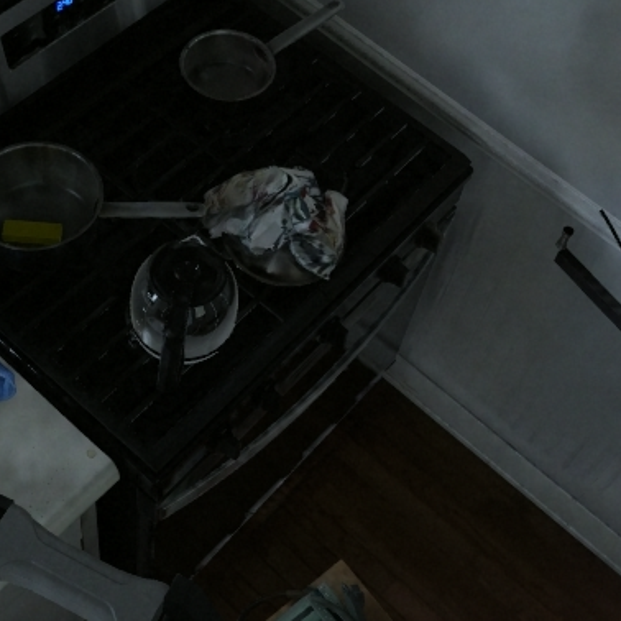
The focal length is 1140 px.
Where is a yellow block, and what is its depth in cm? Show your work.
Pixel: (10, 229)
Endpoints: (3, 230), (62, 234)
Size in pixels = √((62 − 3)² + (234 − 230)²) = 59 px
Physical size ≈ 8.5 cm
Depth = focal length × physical size / size in pixels = 1140 × 8.5 / 59 = 164.2 cm
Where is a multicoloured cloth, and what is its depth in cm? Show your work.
Pixel: (278, 211)
Endpoints: (209, 190), (344, 232)
Size in pixels = √((344 − 209)² + (232 − 190)²) = 141 px
Physical size ≈ 22.2 cm
Depth = focal length × physical size / size in pixels = 1140 × 22.2 / 141 = 179.5 cm
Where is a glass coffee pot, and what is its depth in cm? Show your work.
Pixel: (188, 329)
Endpoints: (140, 343), (226, 264)
Size in pixels = √((226 − 140)² + (343 − 264)²) = 117 px
Physical size ≈ 17.1 cm
Depth = focal length × physical size / size in pixels = 1140 × 17.1 / 117 = 166.6 cm
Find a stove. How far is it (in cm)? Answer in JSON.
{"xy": [68, 383], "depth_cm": 158.4}
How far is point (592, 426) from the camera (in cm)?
228.1
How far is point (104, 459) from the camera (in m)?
1.569
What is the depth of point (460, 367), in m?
2.485
